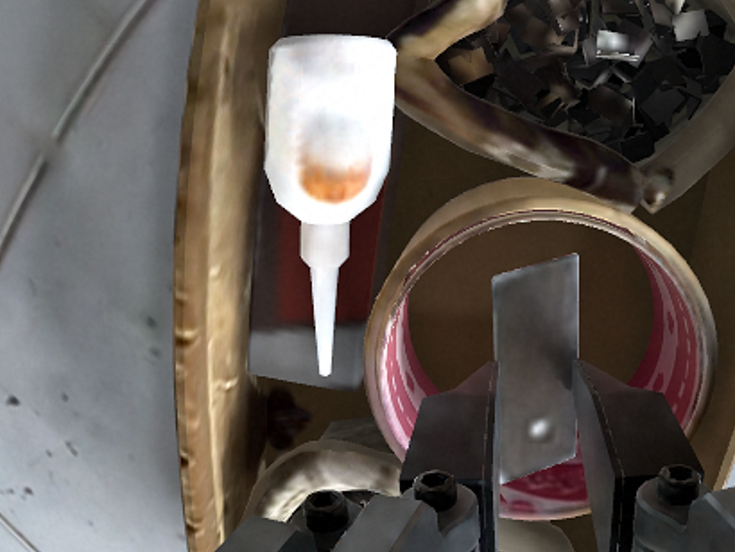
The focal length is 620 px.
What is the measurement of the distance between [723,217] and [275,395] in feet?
0.50

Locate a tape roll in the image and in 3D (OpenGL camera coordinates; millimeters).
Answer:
(673, 334), at (83, -15, -154)

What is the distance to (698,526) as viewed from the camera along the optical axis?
53 mm

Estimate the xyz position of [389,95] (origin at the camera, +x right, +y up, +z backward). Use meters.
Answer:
(0.004, 0.041, -0.139)

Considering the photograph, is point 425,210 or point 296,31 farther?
point 425,210

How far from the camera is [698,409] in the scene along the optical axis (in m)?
0.13

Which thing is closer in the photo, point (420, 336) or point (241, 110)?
point (241, 110)

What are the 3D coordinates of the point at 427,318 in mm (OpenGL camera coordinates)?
(19, -13, -191)

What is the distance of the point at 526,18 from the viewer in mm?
147

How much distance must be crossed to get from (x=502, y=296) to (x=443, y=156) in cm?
6.4

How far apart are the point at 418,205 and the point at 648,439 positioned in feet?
0.38

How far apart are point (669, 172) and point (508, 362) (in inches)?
2.32

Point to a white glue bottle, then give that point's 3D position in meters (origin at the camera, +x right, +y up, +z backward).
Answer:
(341, 97), at (-0.006, 0.038, -0.130)

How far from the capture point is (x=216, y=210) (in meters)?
0.15

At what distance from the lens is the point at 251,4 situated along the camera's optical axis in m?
0.14

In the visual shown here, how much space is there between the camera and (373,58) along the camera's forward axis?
131 mm

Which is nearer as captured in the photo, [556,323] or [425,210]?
[556,323]

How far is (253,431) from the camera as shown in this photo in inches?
7.79

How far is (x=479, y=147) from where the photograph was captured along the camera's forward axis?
0.463ft
